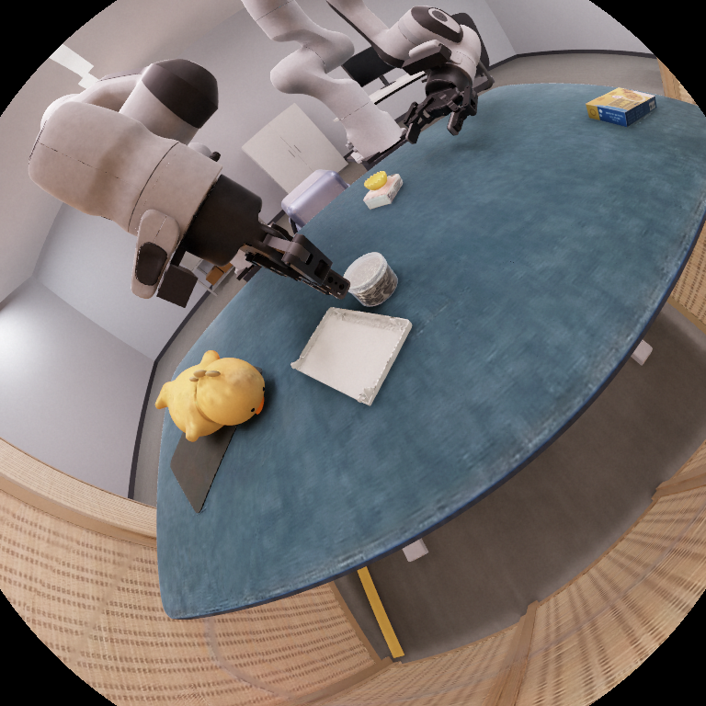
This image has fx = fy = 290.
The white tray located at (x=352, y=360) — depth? Around 12.8 inches
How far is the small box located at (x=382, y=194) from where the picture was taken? Around 18.4 inches
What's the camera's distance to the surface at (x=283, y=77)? Around 18.9 inches
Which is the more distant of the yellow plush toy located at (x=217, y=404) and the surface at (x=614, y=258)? The yellow plush toy located at (x=217, y=404)
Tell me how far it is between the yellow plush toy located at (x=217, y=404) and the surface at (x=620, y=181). Around 22.8 inches
